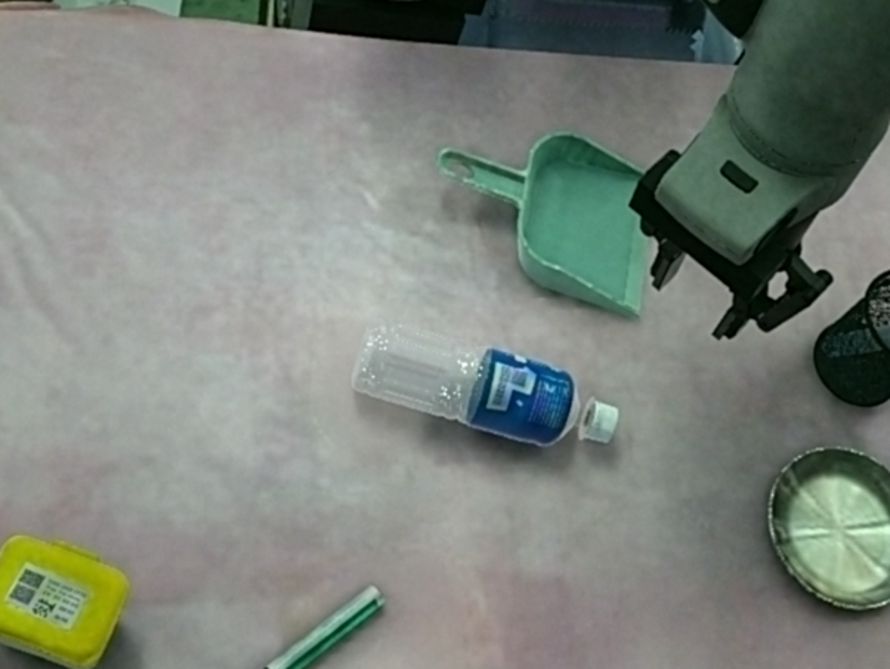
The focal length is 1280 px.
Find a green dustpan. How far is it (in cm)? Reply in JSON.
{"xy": [590, 194], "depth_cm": 112.7}
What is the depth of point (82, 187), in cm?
102.5
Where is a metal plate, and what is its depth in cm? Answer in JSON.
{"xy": [874, 542], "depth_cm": 106.9}
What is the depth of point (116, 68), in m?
1.069
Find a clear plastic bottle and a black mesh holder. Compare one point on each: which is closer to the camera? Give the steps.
Clear plastic bottle: pixel (388, 345), depth: about 96.6 cm
Black mesh holder: pixel (853, 372), depth: about 112.1 cm
Comparison: 96.6 < 112.1
Answer: clear plastic bottle
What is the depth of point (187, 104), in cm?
107.2
